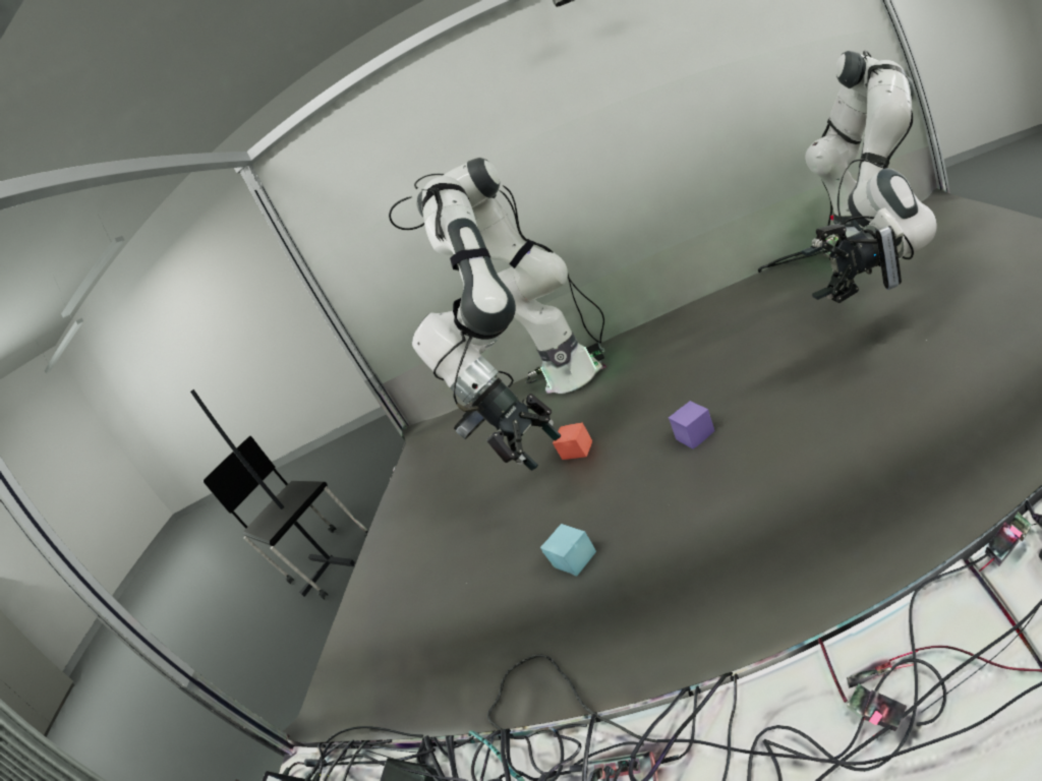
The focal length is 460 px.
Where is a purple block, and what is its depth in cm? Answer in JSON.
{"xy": [686, 422], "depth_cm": 87.2}
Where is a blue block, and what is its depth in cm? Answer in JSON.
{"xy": [574, 549], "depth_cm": 74.7}
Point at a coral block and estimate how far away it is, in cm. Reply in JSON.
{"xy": [576, 438], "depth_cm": 102.6}
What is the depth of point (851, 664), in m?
0.395
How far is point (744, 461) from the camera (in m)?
0.783
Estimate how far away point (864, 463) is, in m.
0.620
